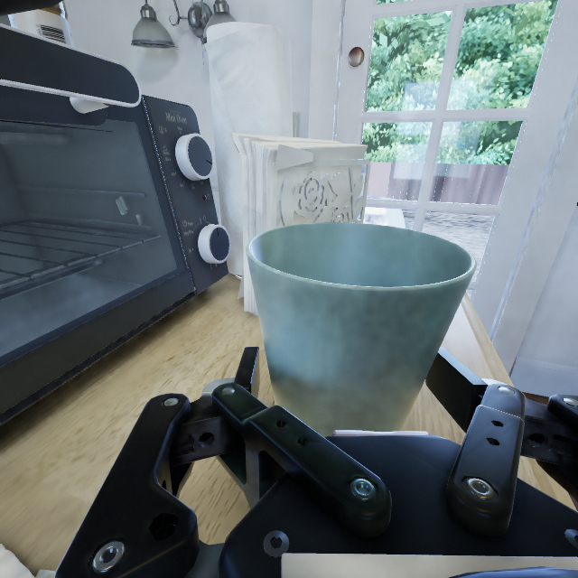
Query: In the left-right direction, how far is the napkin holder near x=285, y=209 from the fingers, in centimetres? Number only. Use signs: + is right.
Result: -2.9
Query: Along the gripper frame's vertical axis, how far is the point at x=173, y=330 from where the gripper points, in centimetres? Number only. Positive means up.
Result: -3.9
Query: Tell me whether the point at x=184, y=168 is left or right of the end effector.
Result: left
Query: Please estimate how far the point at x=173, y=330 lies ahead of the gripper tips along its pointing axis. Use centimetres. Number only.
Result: 13.1
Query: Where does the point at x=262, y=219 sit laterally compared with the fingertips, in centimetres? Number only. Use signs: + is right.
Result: -5.0
